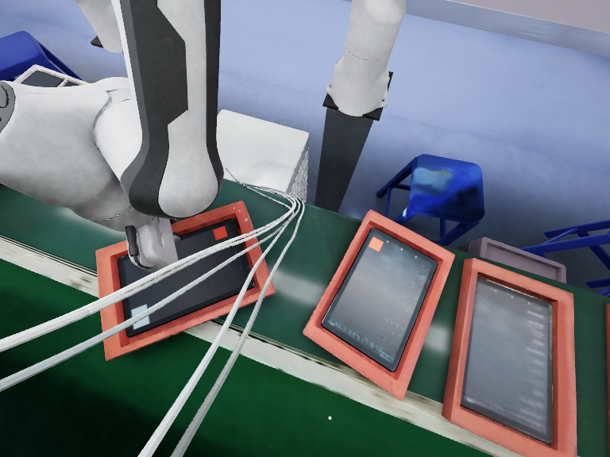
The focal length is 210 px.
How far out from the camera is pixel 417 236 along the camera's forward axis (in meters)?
0.47

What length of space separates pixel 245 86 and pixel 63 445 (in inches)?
77.70

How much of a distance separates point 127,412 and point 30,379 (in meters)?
0.20

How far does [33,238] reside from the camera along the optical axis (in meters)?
0.48

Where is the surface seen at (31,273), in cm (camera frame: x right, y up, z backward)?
(-59.4, -9.7, -46.5)

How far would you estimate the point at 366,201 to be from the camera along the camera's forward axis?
1.35 meters

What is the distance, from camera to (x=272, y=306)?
44.1cm

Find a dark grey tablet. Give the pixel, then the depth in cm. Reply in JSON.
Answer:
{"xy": [504, 336], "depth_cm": 41.3}

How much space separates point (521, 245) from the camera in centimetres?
126.4

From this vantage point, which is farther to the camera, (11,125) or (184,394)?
(11,125)

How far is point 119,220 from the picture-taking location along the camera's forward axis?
29.2 centimetres

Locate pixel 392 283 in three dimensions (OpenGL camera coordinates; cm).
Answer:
(18.2, -11.5, -44.4)

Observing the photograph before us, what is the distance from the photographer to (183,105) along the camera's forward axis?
173 mm

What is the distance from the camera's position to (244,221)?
45.1 cm

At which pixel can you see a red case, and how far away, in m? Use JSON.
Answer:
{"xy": [119, 349], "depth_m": 0.368}

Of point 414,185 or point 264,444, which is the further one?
point 414,185

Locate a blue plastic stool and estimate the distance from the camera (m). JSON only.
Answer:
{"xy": [450, 187], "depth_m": 0.883}

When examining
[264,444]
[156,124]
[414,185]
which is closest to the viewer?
[156,124]

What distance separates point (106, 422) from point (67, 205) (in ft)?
1.33

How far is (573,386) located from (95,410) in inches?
33.58
